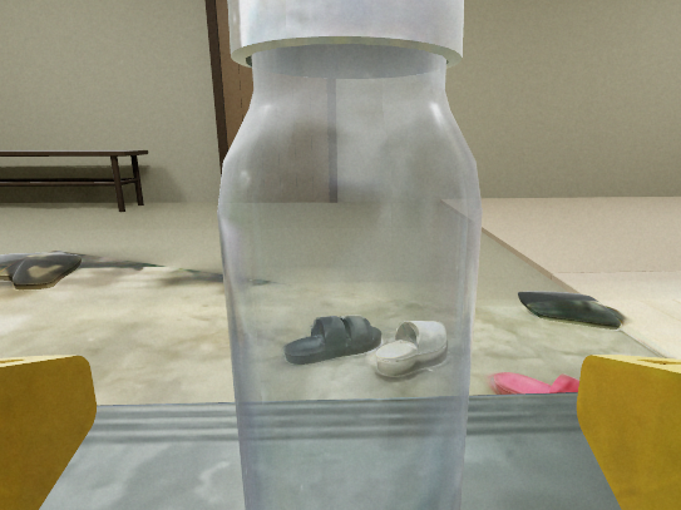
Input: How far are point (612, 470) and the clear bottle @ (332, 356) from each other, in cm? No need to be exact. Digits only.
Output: 5
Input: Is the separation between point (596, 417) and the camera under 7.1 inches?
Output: Yes.
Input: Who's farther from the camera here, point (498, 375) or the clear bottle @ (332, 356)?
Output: point (498, 375)
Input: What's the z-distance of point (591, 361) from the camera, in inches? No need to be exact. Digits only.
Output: 3
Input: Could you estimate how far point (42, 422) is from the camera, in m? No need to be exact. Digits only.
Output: 0.07
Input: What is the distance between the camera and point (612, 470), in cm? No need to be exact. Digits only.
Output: 7
